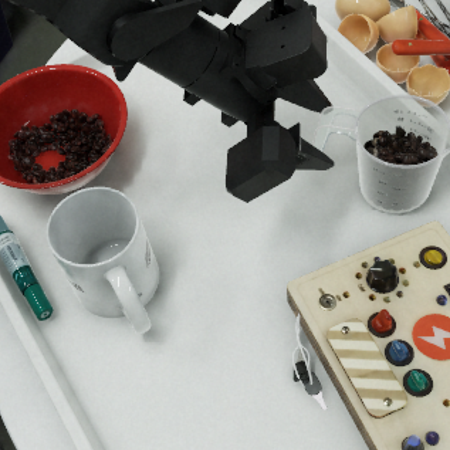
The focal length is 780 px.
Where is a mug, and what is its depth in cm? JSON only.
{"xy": [108, 219], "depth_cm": 72.7}
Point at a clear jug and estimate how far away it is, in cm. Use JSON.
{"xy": [422, 115], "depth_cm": 71.8}
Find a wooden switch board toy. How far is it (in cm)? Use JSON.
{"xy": [392, 365], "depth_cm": 62.5}
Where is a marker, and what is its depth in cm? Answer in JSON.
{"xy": [0, 237], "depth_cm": 76.4}
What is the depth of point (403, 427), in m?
0.596
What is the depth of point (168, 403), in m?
0.668
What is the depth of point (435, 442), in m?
0.583
